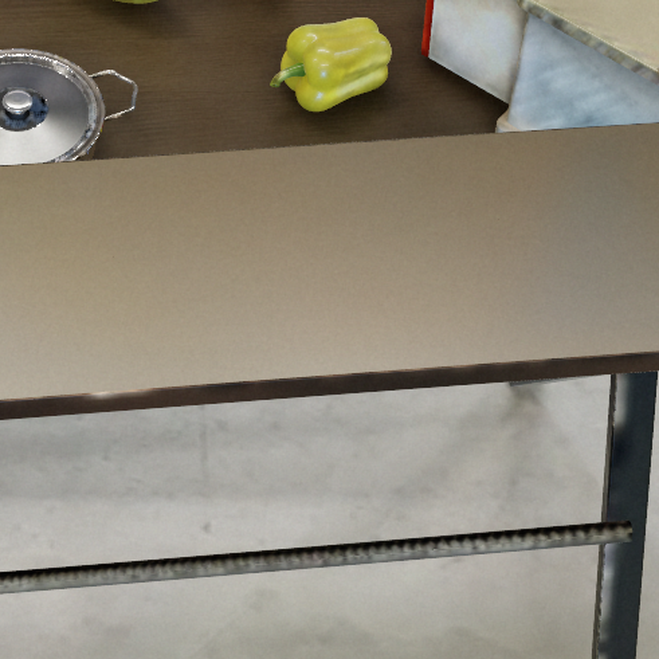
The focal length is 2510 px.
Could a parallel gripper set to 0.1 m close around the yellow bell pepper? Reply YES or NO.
YES
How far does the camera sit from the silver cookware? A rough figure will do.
About 1.4 m
